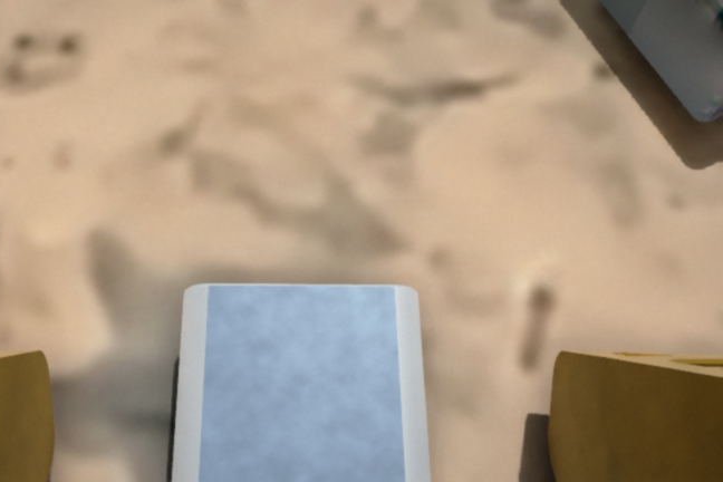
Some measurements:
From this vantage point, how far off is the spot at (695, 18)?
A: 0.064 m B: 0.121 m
B
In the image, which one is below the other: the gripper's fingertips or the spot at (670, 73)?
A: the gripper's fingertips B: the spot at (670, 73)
A
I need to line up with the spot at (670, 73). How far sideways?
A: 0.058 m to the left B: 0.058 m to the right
B
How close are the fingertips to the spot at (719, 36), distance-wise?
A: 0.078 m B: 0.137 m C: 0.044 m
A
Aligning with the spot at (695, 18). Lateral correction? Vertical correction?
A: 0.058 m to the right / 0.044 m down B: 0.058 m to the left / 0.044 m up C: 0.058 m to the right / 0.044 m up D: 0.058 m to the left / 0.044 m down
C
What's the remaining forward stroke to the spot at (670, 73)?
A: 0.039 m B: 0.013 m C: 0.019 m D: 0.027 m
A
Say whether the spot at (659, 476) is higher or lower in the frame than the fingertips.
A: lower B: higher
A
